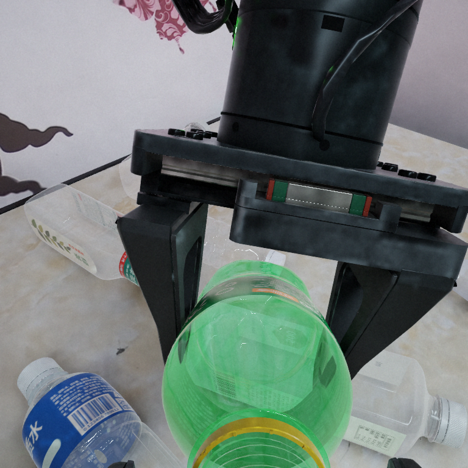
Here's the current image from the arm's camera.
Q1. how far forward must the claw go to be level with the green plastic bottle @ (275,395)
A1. 1.3 cm

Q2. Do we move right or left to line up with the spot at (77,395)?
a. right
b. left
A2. b. left

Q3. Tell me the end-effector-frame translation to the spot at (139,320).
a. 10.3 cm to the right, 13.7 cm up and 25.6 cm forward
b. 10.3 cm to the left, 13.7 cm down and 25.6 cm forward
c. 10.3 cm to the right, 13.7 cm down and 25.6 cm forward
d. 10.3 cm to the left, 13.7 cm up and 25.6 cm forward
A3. b. 10.3 cm to the left, 13.7 cm down and 25.6 cm forward

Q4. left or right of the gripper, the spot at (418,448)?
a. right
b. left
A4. a. right

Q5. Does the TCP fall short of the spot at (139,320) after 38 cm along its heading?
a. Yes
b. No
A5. b. No

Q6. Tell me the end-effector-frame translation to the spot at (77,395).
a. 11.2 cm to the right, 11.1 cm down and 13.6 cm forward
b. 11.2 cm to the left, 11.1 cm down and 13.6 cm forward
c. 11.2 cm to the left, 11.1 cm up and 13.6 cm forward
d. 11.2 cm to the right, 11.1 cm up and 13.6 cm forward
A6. b. 11.2 cm to the left, 11.1 cm down and 13.6 cm forward

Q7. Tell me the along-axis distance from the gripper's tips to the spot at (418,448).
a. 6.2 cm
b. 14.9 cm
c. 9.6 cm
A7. b. 14.9 cm

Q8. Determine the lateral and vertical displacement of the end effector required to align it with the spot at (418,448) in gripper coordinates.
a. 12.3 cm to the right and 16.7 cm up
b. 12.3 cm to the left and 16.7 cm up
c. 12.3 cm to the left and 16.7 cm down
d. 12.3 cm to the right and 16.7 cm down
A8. d. 12.3 cm to the right and 16.7 cm down

